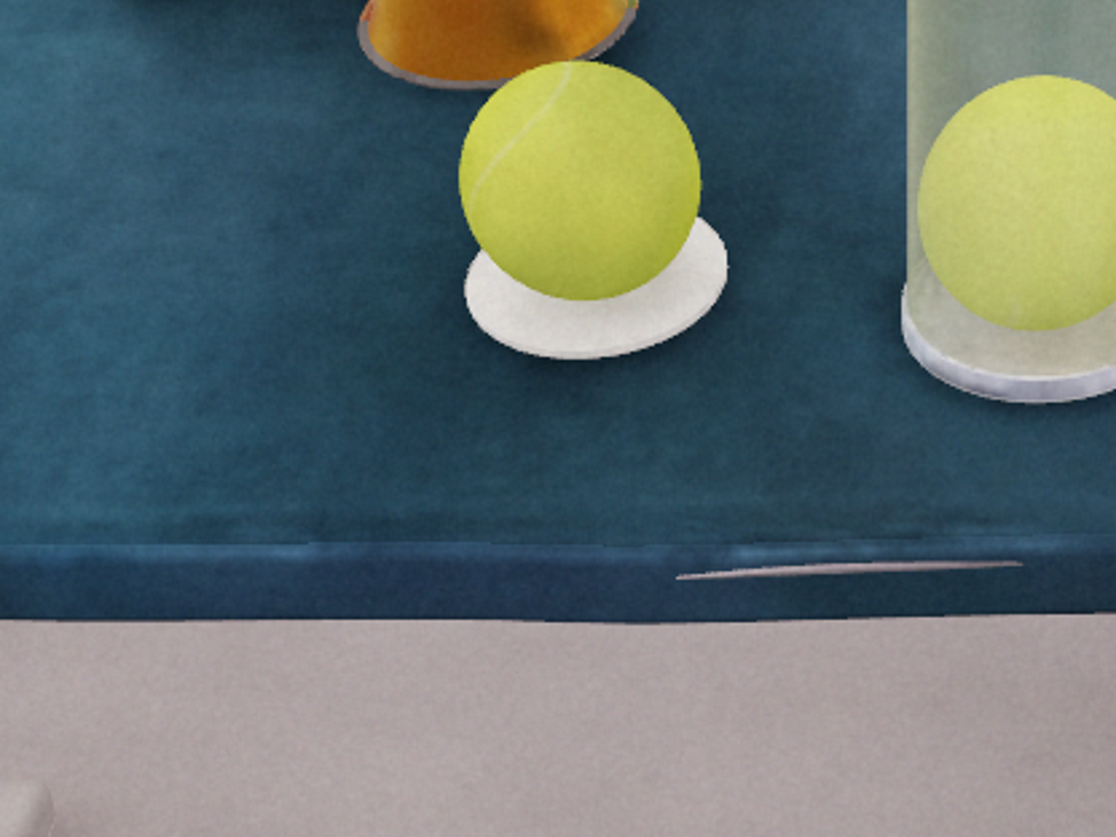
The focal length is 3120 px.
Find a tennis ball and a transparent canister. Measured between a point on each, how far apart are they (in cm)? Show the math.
Tennis ball: pixel (618, 167), depth ~ 81.1 cm
Transparent canister: pixel (1050, 256), depth ~ 77.2 cm
Offset in the image plane ~ 11.0 cm
Depth offset = 81.1 - 77.2 = 3.9 cm
Distance = sqrt(offset in the image plane**2 + depth offset**2) = sqrt(11.0**2 + 3.9**2) = 11.7 cm
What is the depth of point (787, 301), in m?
0.84
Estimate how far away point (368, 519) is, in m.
0.79
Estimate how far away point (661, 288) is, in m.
0.85
